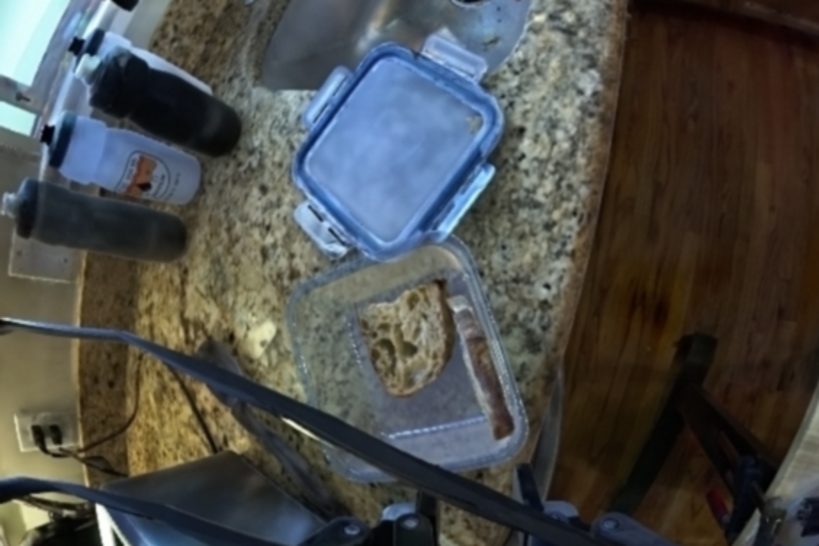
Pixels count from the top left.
> Hey, is the dark serving spoon located at 336,510 within 63 centimeters of your fingertips right now? Write 1 for yes and 0 for no.
1
> Hey, is the blue container lid located at 375,189 within 40 centimeters of your fingertips right now? Write 1 for yes and 0 for no.
1
> Hey, is the point at 128,106 within 20 centimeters of your fingertips right now? Write 1 for yes and 0 for no.
0
> Hey, is the black bottle located at 211,132 within 71 centimeters of your fingertips right now? Write 1 for yes and 0 for no.
1
> Hey, is the point at 491,238 within 10 centimeters of your fingertips right now? Write 1 for yes and 0 for no.
0
> Hey, is the point at 494,408 within 4.2 centimeters of your fingertips right now? Write 1 for yes and 0 for no.
0
